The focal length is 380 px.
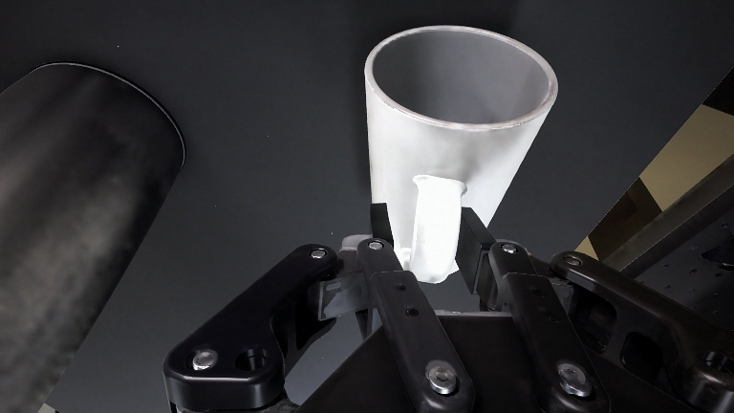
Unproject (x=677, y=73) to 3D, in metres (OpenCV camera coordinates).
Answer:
(0.174, -0.075, 0.214)

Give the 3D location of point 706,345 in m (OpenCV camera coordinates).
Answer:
(0.077, 0.031, 0.086)

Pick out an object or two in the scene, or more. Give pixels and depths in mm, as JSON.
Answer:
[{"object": "white mug", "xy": [433, 150], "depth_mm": 153}]

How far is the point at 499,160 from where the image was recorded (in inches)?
6.23

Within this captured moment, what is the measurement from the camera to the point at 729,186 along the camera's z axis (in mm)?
298

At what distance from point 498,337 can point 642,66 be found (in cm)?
20.3

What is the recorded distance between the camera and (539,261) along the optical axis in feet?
0.43

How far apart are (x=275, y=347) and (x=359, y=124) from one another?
0.593ft

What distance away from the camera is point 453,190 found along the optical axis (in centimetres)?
15.2

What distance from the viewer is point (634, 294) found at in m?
0.10

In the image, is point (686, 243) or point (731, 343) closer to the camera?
point (731, 343)

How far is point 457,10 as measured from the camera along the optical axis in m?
0.19

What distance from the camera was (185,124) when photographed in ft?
0.80

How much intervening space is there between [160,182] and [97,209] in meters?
0.05

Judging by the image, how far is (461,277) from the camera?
0.37 meters

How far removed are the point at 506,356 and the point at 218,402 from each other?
2.42 inches

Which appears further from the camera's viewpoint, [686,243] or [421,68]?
[686,243]

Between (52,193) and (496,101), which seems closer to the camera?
(52,193)
